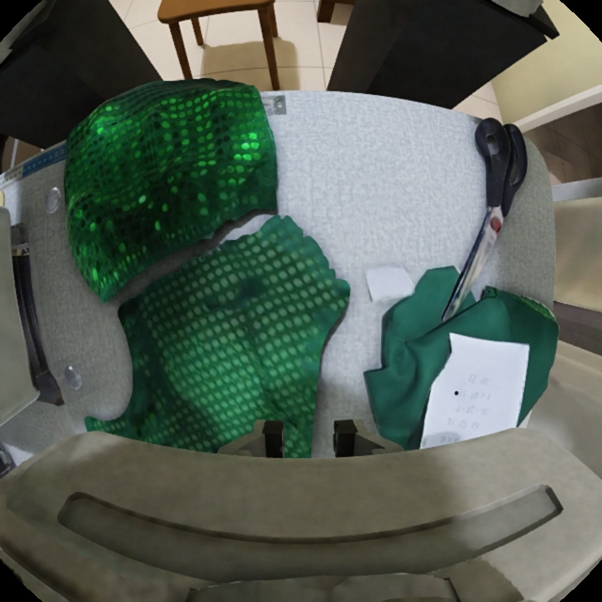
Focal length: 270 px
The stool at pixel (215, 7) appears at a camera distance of 383 mm.
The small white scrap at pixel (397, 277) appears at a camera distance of 213 mm.
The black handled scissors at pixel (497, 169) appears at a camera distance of 195 mm.
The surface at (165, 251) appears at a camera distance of 181 mm.
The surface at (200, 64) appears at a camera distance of 792 mm.
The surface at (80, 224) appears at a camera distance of 160 mm.
